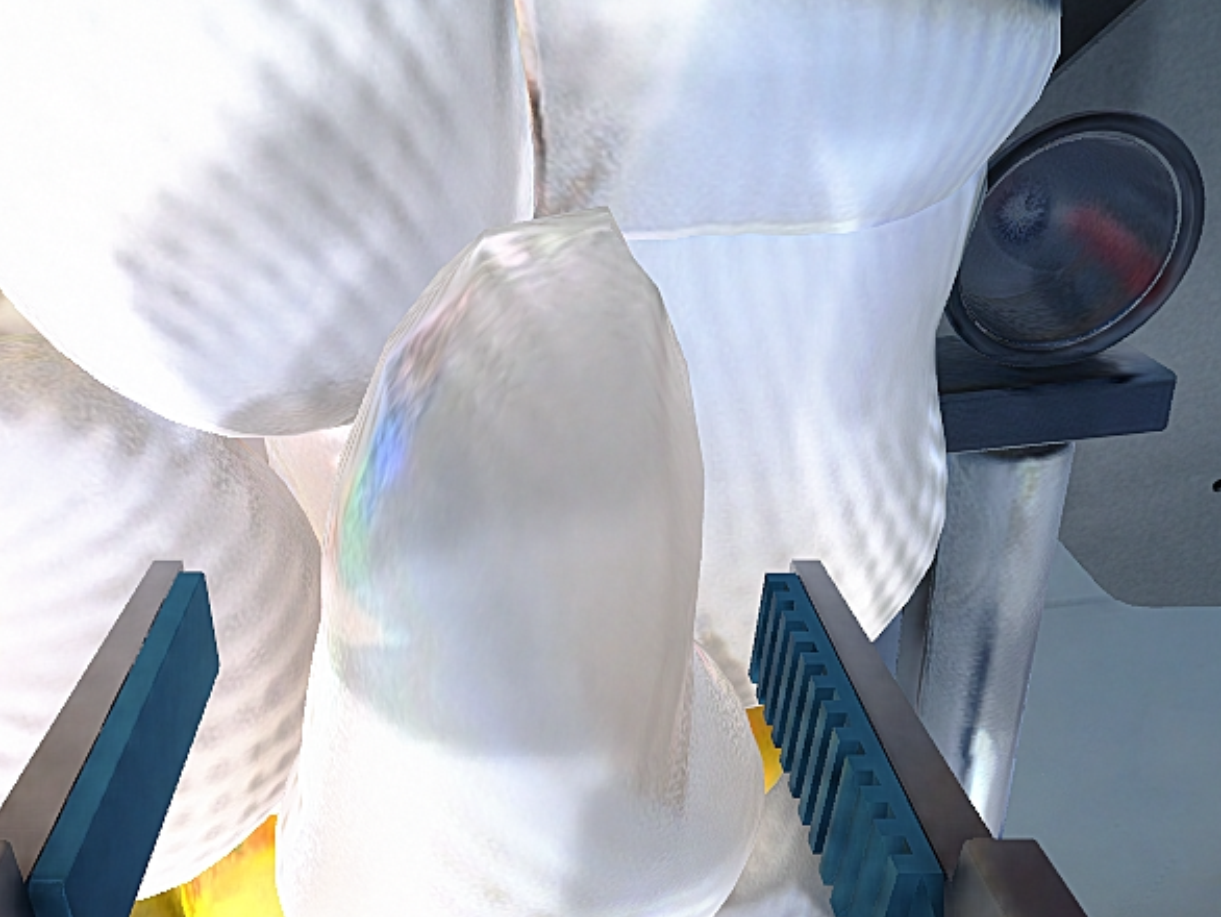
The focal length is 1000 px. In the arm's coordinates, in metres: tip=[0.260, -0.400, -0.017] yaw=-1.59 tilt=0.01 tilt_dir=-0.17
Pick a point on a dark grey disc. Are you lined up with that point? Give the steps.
Dark grey disc: pixel (1053, 182)
Spot straight below the gripper: (486, 496)
Offset right in the picture ≈ 0.202 m
Offset up in the picture ≈ 0.003 m
Picture right, in the arm's axes = (cos(yaw), sin(yaw)) = (cos(-1.59), sin(-1.59)) = (-0.019, -1.000)
Picture up, in the arm's axes = (-sin(yaw), cos(yaw)) = (1.000, -0.019)
Move = offset right × picture right + offset up × picture up = 0.202 × (-0.019, -1.000) + 0.003 × (1.000, -0.019) = (-0.001, -0.202) m
Target = tip + move = (0.260, -0.400) + (-0.001, -0.202) = (0.259, -0.602) m
Distance to move = √((-0.001)² + (-0.202)²) = 0.202 m
Lined up (within 0.02 m)? 0.202 ≥ 0.02, so no
